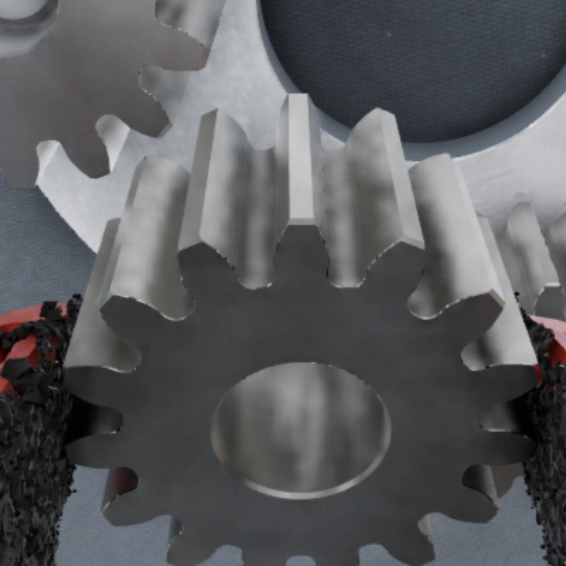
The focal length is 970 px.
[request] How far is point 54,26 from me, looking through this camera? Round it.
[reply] 11cm.
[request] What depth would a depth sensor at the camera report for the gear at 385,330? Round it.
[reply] 8cm.
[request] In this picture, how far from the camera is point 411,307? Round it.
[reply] 8cm.
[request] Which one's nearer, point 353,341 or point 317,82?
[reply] Point 353,341.
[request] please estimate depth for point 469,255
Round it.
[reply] 8cm.
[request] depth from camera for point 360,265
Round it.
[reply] 8cm.
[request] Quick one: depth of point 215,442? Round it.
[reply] 8cm.
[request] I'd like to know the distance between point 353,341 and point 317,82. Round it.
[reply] 9cm.
